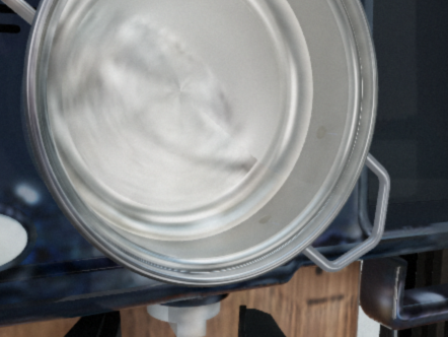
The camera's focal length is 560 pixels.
- planar fingertip move to the spot at (400,279) (centimeters; count left and up as positive): [-8.9, +0.8]
- the spot at (135,331) sideways correction (centimeters; use signs: + is left): +1.8
- tool tip to the spot at (135,331) along axis (centimeters): 2.1
